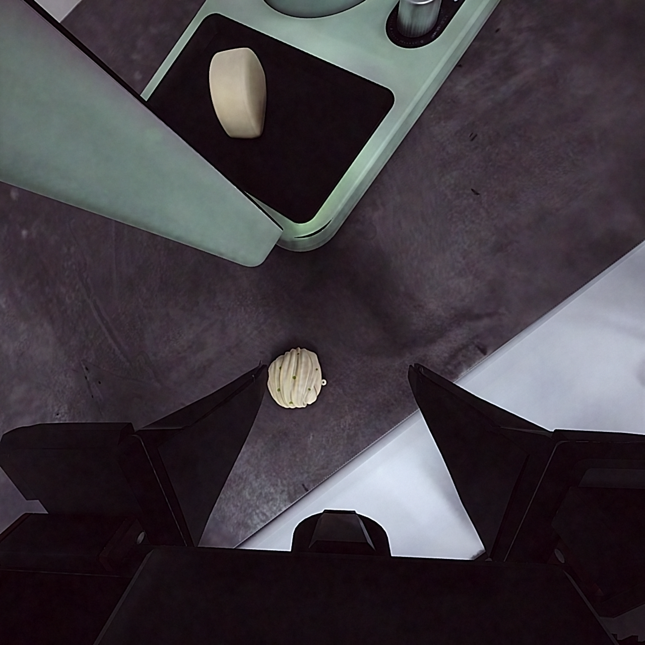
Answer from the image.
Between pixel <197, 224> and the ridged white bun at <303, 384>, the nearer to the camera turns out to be pixel <197, 224>.
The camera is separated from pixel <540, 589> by 25 mm.
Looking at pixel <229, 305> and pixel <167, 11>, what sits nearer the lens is pixel <229, 305>.
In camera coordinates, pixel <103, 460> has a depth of 46 mm.
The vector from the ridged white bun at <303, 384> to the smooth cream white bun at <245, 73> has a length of 259 mm.
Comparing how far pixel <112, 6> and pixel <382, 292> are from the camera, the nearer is pixel <382, 292>.
